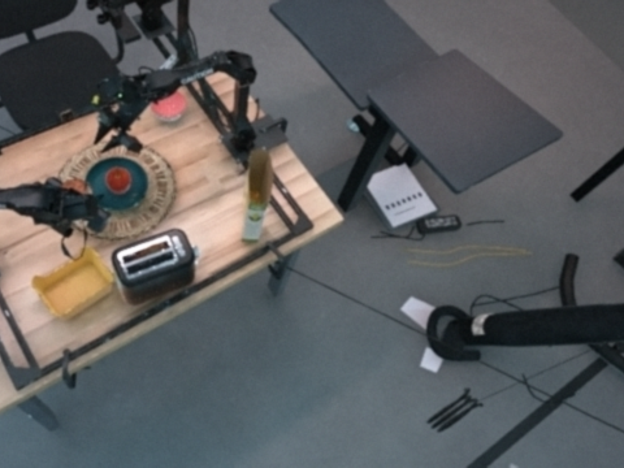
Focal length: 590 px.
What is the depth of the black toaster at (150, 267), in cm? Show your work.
Actual size ≈ 25.0 cm
Opposite edges: (115, 280), (200, 250)
Apparent size = √((200 − 115)² + (280 − 250)²) = 90 px
Distance = focal length × actual size ÷ apparent size = 590 × 25.0 ÷ 90 = 163.9 cm
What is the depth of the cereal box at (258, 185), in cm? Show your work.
Actual size ≈ 29.7 cm
Opposite edges: (249, 241), (264, 150)
Apparent size = √((264 − 249)² + (241 − 150)²) = 92 px
Distance = focal length × actual size ÷ apparent size = 590 × 29.7 ÷ 92 = 190.5 cm
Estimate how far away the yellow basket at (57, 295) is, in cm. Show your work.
Actual size ≈ 14.5 cm
Opposite edges: (62, 265), (89, 305)
Apparent size = √((89 − 62)² + (305 − 265)²) = 48 px
Distance = focal length × actual size ÷ apparent size = 590 × 14.5 ÷ 48 = 178.2 cm
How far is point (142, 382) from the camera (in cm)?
240.1
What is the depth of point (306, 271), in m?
2.74
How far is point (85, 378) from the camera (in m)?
2.37
